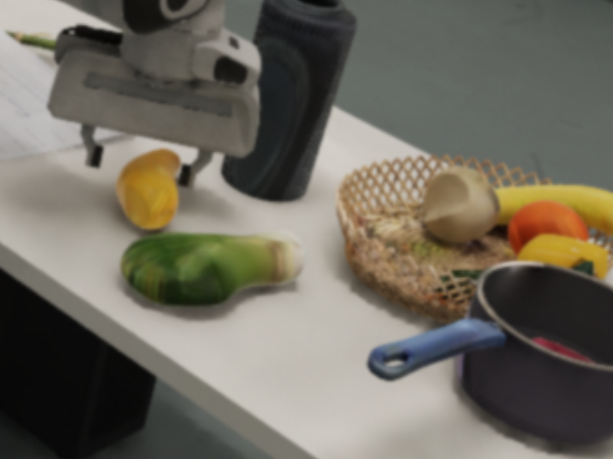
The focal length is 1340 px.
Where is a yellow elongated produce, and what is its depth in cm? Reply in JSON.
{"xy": [144, 191], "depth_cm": 125.3}
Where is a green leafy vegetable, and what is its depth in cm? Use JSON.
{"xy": [180, 254], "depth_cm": 117.5}
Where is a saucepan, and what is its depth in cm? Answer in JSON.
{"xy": [525, 389], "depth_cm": 107.7}
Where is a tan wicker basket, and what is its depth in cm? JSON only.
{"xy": [389, 240], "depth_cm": 135.1}
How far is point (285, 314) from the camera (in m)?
1.203
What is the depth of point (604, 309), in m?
1.180
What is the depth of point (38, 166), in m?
1.360
